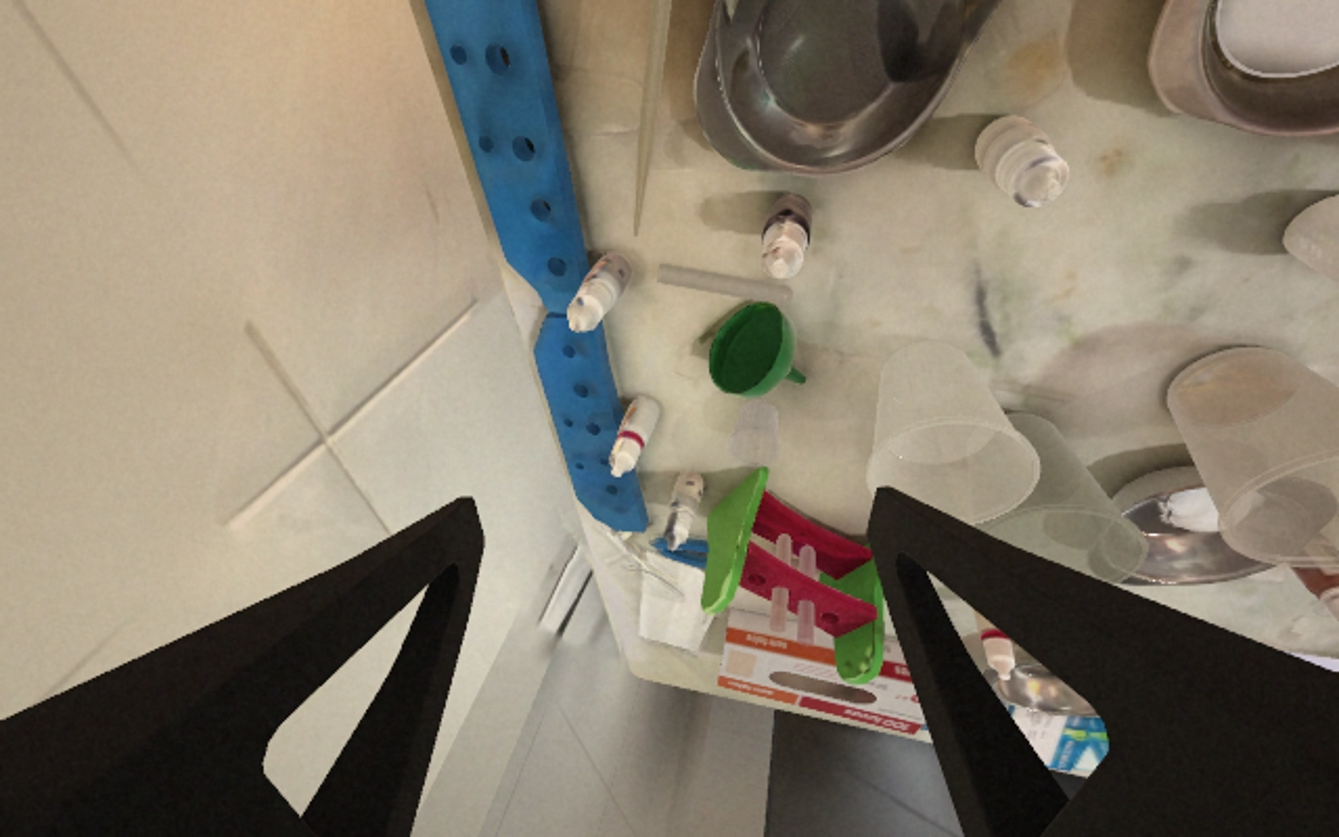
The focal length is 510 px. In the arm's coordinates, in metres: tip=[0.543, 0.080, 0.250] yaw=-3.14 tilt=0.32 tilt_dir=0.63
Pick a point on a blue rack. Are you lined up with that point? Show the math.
Blue rack: at (494, 130)
Where the gripper would land: (765, 211)
Error right in the picture ≈ -0.135 m
Error up in the picture ≈ 0.034 m
Picture right, in the arm's axes = (cos(yaw), sin(yaw)) = (cos(-3.14), sin(-3.14)) = (-1.000, -0.002)
Picture up, in the arm's axes = (-sin(yaw), cos(yaw)) = (0.002, -1.000)
Move = error right × picture right + error up × picture up = -0.135 × (-1.000, -0.002) + 0.034 × (0.002, -1.000) = (0.135, -0.034) m
New position = tip + move = (0.543, 0.080) + (0.135, -0.034) = (0.678, 0.046) m
Distance to move = √(0.135² + (-0.034)²) = 0.139 m
Lined up (within 0.02 m)? 0.139 ≥ 0.02, so no
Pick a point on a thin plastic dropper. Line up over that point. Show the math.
Thin plastic dropper: at (647, 126)
Where the gripper would land: (765, 211)
Error right in the picture ≈ -0.059 m
Error up in the picture ≈ 0.037 m
Picture right, in the arm's axes = (cos(yaw), sin(yaw)) = (cos(-3.14), sin(-3.14)) = (-1.000, -0.002)
Picture up, in the arm's axes = (-sin(yaw), cos(yaw)) = (0.002, -1.000)
Move = error right × picture right + error up × picture up = -0.059 × (-1.000, -0.002) + 0.037 × (0.002, -1.000) = (0.059, -0.037) m
New position = tip + move = (0.543, 0.080) + (0.059, -0.037) = (0.602, 0.043) m
Distance to move = √(0.059² + (-0.037)²) = 0.070 m
Already lined up (within 0.02 m)? 0.070 ≥ 0.02, so no
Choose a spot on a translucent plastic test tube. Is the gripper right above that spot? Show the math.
Translucent plastic test tube: at (695, 277)
Where the gripper would land: (765, 211)
Error right in the picture ≈ -0.033 m
Error up in the picture ≈ -0.035 m
Picture right, in the arm's axes = (cos(yaw), sin(yaw)) = (cos(-3.14), sin(-3.14)) = (-1.000, -0.002)
Picture up, in the arm's axes = (-sin(yaw), cos(yaw)) = (0.002, -1.000)
Move = error right × picture right + error up × picture up = -0.033 × (-1.000, -0.002) + (-0.035) × (0.002, -1.000) = (0.033, 0.035) m
New position = tip + move = (0.543, 0.080) + (0.033, 0.035) = (0.576, 0.115) m
Distance to move = √(0.033² + 0.035²) = 0.048 m
Lined up (within 0.02 m)? 0.048 ≥ 0.02, so no
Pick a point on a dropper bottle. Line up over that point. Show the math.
Dropper bottle: at (685, 482)
Where the gripper would land: (765, 211)
Error right in the picture ≈ -0.037 m
Error up in the picture ≈ -0.202 m
Picture right, in the arm's axes = (cos(yaw), sin(yaw)) = (cos(-3.14), sin(-3.14)) = (-1.000, -0.002)
Picture up, in the arm's axes = (-sin(yaw), cos(yaw)) = (0.002, -1.000)
Move = error right × picture right + error up × picture up = -0.037 × (-1.000, -0.002) + (-0.202) × (0.002, -1.000) = (0.037, 0.202) m
New position = tip + move = (0.543, 0.080) + (0.037, 0.202) = (0.580, 0.282) m
Distance to move = √(0.037² + 0.202²) = 0.205 m
Already lined up (within 0.02 m)? 0.205 ≥ 0.02, so no
